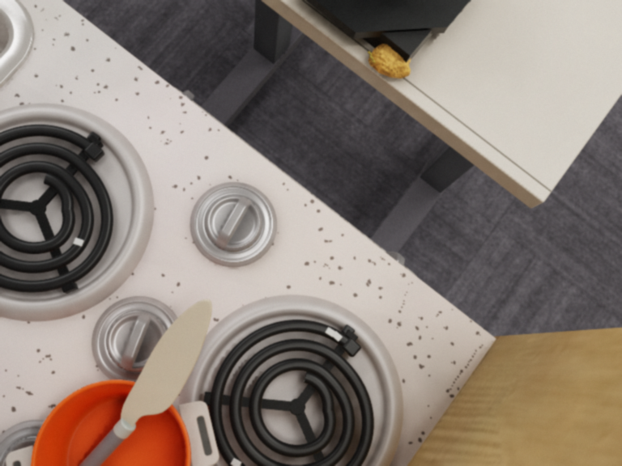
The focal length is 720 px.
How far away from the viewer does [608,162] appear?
114.4 cm

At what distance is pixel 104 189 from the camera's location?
44.6 cm

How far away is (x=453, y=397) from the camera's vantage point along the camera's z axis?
0.459 metres

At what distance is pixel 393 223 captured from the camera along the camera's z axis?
3.494ft

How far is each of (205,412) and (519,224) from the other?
81.8 cm

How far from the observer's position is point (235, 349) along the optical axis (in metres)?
0.435

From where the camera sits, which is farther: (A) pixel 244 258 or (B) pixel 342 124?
(B) pixel 342 124

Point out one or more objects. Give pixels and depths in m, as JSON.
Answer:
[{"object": "beige utensil", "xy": [175, 355], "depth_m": 0.383}, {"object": "knob", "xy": [223, 230], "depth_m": 0.446}]

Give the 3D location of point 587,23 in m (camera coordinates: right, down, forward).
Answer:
(0.193, -0.147, 0.501)

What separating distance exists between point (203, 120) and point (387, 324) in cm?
18.0

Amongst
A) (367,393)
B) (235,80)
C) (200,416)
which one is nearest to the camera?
(200,416)

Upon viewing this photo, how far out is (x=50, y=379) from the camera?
0.438 m

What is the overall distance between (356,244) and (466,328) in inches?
3.54

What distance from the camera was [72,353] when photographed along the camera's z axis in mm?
441

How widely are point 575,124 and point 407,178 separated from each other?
2.041ft

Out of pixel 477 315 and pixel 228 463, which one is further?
pixel 477 315

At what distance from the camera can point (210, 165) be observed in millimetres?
469

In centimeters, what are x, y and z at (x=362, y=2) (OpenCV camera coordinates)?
(3.3, -14.7, 45.8)
